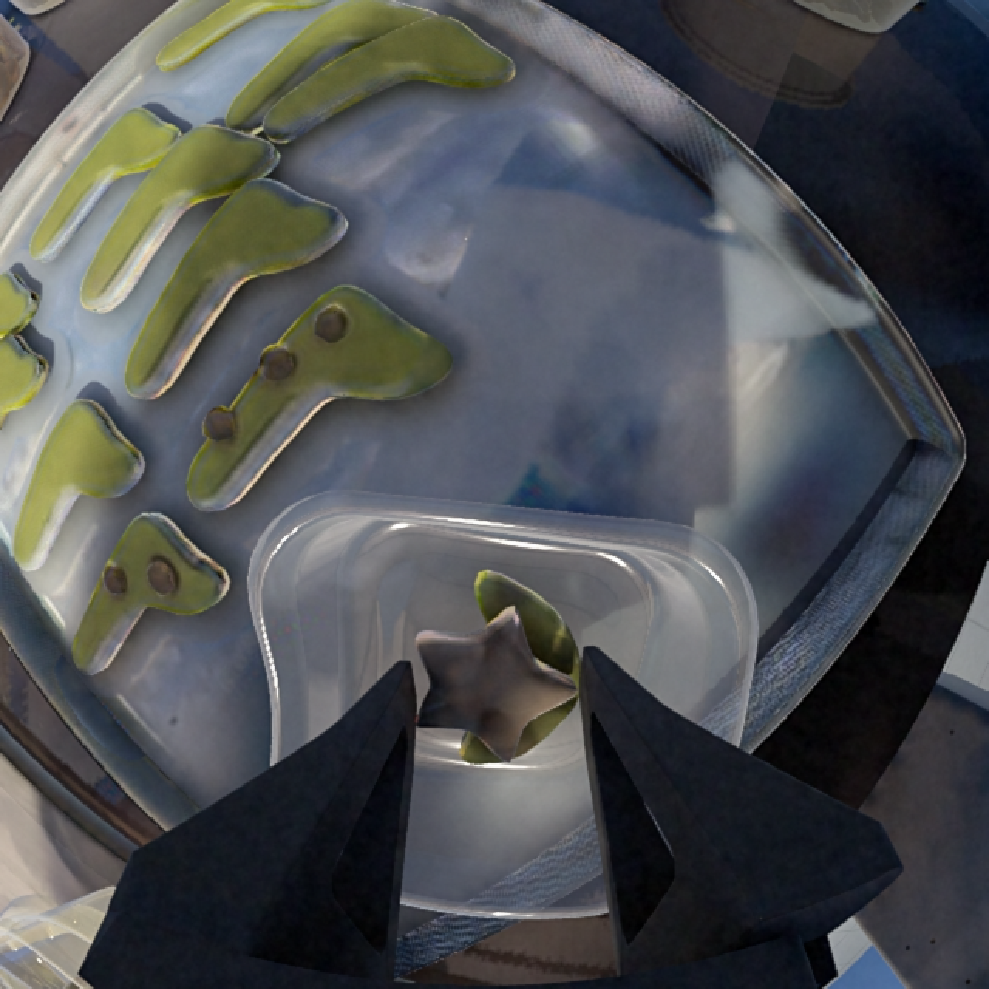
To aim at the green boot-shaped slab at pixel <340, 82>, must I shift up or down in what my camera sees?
up
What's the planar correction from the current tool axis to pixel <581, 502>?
right 0.021 m, up 0.031 m
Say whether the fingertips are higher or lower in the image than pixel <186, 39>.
lower
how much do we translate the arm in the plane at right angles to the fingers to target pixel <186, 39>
left 0.110 m, up 0.189 m
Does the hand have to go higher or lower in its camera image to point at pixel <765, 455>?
up
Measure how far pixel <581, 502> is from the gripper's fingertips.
0.045 m
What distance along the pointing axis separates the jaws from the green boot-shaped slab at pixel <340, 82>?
0.060 m
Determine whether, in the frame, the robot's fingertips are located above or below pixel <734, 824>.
above
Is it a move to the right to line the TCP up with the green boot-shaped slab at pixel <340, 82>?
no
